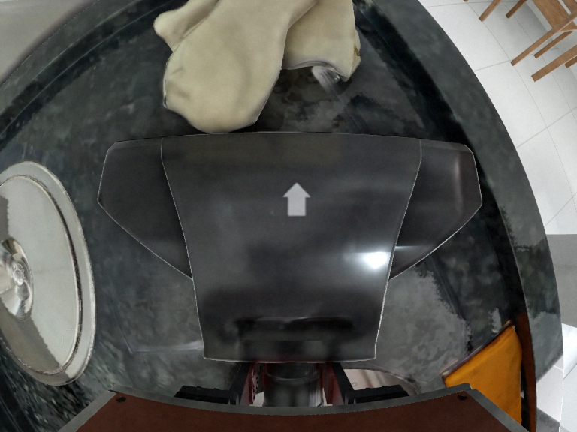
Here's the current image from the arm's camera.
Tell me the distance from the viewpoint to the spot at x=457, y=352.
0.177 metres

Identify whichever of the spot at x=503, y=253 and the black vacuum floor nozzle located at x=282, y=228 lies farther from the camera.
the spot at x=503, y=253

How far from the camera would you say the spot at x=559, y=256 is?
0.344 metres

